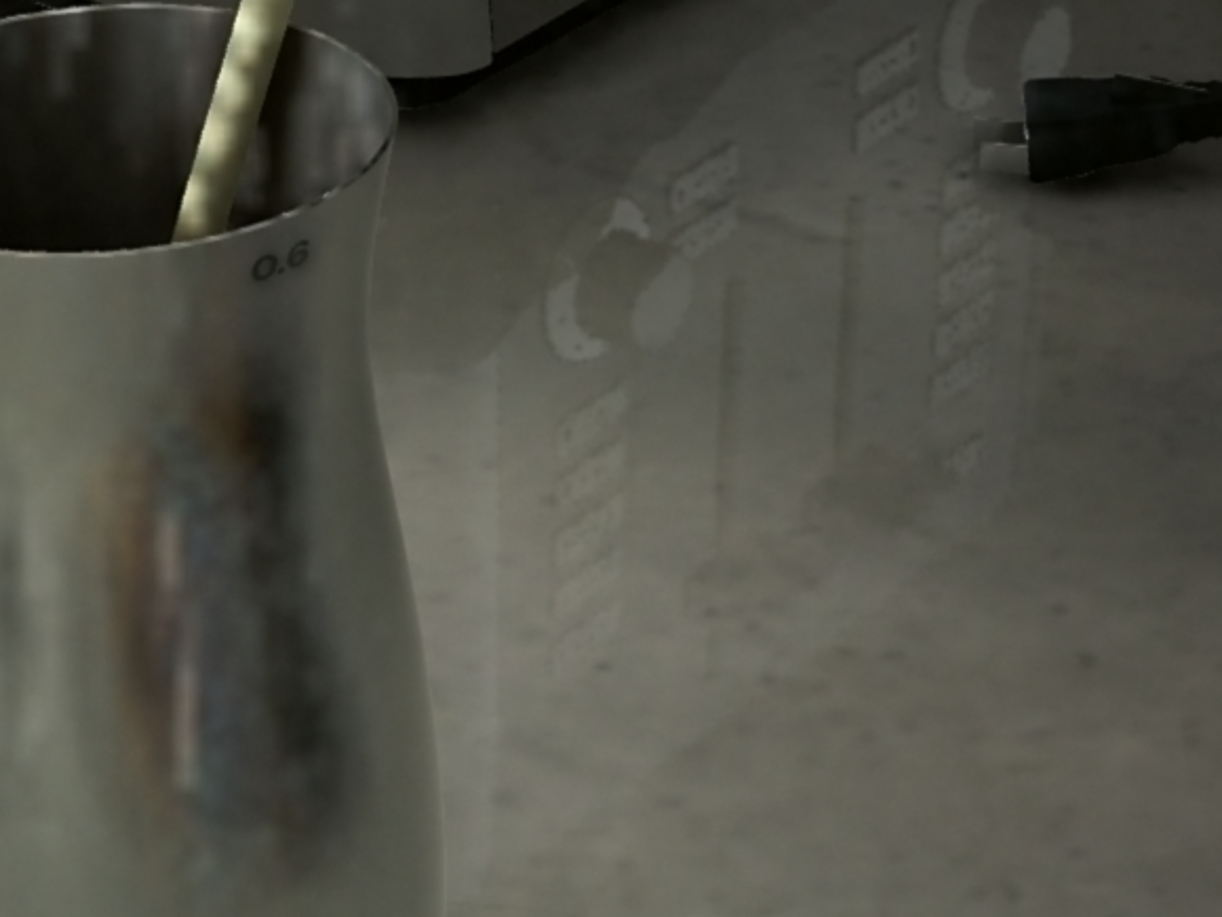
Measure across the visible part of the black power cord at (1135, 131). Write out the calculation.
Physical span ≈ 1.7 cm
Opposite edges: (1131, 75), (1138, 162)
Apparent span = √((1138 - 1131)² + (162 - 75)²) = 87 px
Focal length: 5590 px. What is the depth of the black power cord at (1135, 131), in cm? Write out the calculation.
Depth = focal length · physical span / apparent span = 5590 · 1.7 / 87 = 109.2 cm
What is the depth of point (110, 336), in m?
0.753
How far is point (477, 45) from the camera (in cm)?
112.9
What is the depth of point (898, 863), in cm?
90.0
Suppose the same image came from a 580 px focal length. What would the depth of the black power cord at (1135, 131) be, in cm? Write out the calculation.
Depth = focal length · physical span / apparent span = 580 · 1.7 / 87 = 11.3 cm
